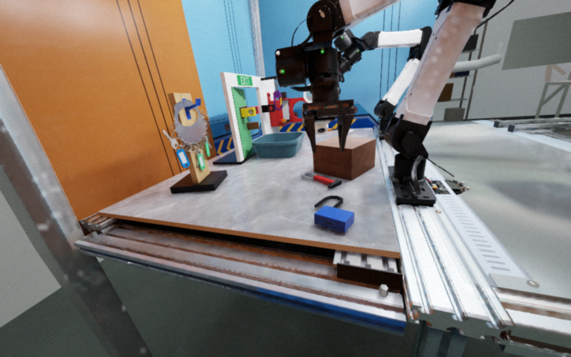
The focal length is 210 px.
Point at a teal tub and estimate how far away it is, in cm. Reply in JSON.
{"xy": [284, 144], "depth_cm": 78.7}
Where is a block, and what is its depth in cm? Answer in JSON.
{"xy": [330, 157], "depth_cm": 58.5}
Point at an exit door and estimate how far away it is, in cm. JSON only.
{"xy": [230, 95], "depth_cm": 72.8}
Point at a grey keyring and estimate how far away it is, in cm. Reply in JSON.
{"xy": [189, 135], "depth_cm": 55.5}
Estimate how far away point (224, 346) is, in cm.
91.3
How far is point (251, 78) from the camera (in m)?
0.882
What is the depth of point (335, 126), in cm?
139.2
